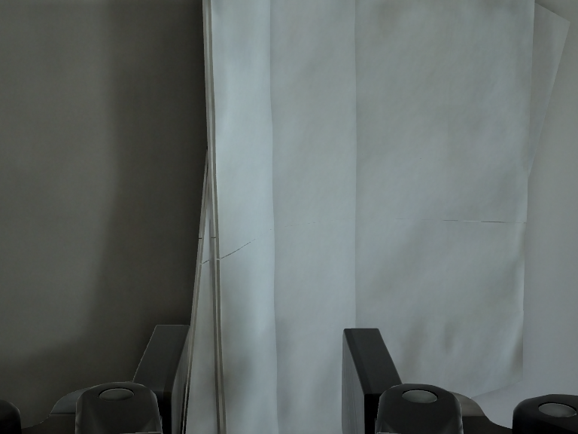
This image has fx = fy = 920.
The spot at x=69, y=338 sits 18 cm from the camera.
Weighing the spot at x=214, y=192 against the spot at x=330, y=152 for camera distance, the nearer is the spot at x=214, y=192.
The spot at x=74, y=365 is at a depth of 18 cm.
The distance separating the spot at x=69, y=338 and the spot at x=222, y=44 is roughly 7 cm.
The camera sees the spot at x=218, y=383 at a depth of 17 cm.
